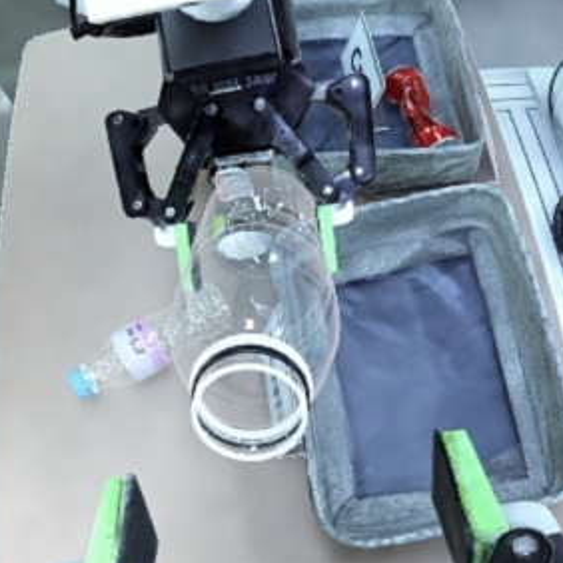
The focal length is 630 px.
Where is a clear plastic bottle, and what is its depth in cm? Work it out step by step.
Position in the image: (242, 254)
Edge pixels: (172, 313), (339, 313)
Apparent span = 339 - 172 = 167 px
Real span ≈ 6.7 cm
Depth = focal length * real span / apparent span = 630 * 6.7 / 167 = 25.3 cm
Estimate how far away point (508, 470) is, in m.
0.549
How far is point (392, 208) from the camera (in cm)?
54.6
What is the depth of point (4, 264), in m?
0.675
